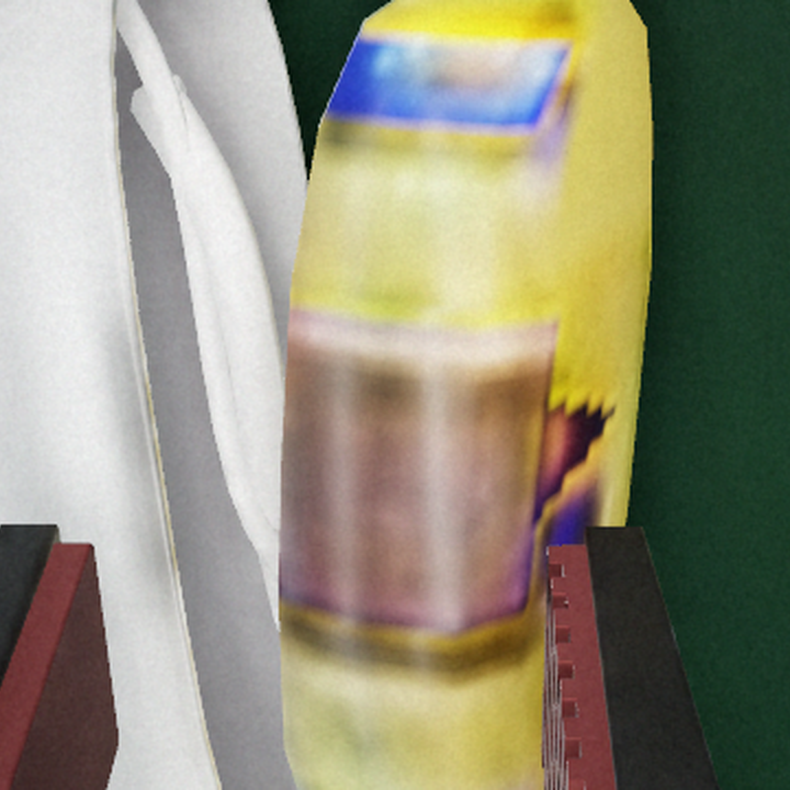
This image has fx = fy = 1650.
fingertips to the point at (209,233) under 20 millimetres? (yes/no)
no

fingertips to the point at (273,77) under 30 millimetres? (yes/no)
no

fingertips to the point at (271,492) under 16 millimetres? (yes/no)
no

